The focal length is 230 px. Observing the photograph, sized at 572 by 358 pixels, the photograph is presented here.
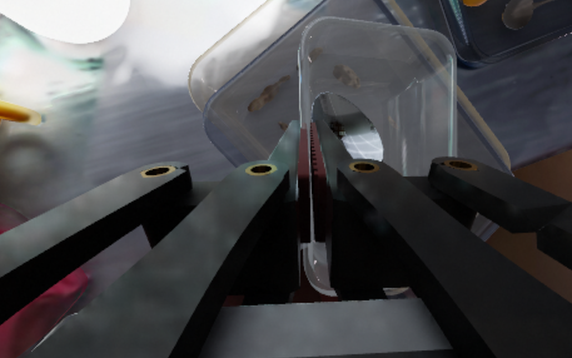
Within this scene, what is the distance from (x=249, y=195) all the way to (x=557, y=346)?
3.4 centimetres

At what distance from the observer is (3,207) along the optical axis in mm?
267

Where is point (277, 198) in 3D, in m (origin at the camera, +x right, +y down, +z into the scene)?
(-0.001, 0.003, 0.039)

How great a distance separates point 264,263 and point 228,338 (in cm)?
2.8

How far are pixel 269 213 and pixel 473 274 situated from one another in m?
0.026

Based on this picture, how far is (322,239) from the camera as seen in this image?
0.064 meters

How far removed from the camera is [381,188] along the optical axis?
3.6 cm

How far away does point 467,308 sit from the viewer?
0.016m

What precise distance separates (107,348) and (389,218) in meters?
0.028

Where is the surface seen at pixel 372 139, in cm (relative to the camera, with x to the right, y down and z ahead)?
(5.6, -2.4, 14.0)

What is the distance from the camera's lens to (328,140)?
82 mm

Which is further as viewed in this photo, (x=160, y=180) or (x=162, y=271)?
(x=160, y=180)

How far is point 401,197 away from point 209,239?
0.027m

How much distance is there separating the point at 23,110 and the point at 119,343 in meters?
0.314

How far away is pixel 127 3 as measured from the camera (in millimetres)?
265

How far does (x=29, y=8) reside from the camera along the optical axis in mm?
217

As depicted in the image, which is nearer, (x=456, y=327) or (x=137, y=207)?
(x=456, y=327)

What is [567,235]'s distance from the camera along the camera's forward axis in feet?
0.073

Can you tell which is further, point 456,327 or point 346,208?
point 346,208

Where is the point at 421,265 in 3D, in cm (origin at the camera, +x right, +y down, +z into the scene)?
(1.4, 0.9, 2.1)

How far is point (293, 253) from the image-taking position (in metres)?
0.048
